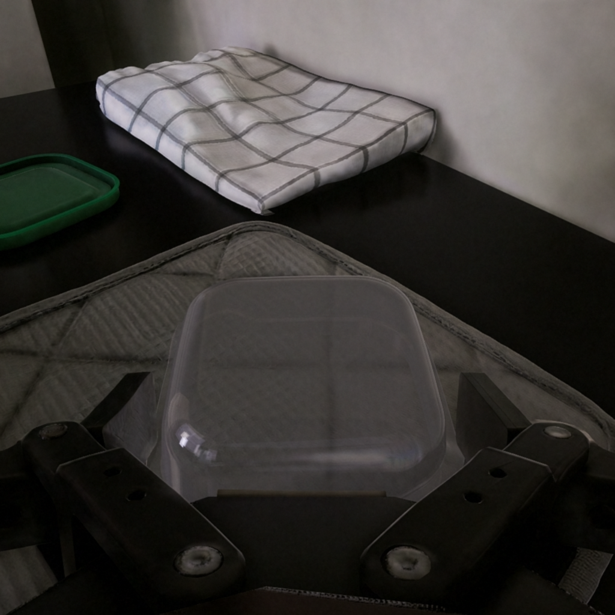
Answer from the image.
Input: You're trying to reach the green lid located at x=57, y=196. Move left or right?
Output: left
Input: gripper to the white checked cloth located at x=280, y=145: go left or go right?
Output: left
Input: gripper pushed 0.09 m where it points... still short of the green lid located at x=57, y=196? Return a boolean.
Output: True
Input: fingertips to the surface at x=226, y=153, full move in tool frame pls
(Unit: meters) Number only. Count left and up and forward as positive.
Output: [+0.049, +0.077, +0.196]
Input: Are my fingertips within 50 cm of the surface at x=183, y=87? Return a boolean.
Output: True
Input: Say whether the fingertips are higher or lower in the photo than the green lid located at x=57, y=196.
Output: Lower
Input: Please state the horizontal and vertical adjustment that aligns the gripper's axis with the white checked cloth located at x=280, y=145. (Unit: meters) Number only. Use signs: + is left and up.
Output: [+0.017, +0.082]
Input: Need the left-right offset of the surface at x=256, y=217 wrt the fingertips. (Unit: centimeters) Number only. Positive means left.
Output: +2.7
